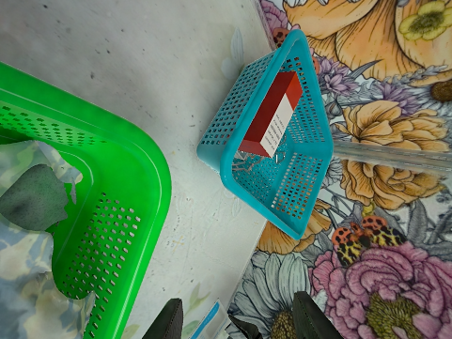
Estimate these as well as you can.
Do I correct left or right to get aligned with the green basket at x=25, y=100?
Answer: left
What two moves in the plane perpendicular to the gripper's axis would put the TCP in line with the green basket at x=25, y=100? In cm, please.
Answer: 11.1 centimeters left and 7.9 centimeters up
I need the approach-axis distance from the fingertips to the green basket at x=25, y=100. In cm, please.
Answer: 5.5 centimeters
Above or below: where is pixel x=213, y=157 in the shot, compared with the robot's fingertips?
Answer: above
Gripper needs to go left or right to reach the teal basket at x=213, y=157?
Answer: left
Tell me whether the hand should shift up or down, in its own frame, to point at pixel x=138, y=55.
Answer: up
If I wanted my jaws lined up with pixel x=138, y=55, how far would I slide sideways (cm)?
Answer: 11.0 centimeters left
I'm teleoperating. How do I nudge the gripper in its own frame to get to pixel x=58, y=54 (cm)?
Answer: 15.9 centimeters left, 11.4 centimeters up and 15.1 centimeters forward
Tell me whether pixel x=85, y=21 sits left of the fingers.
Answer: yes
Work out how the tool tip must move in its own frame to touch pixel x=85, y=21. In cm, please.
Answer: 14.2 centimeters left, 14.6 centimeters up and 17.1 centimeters forward
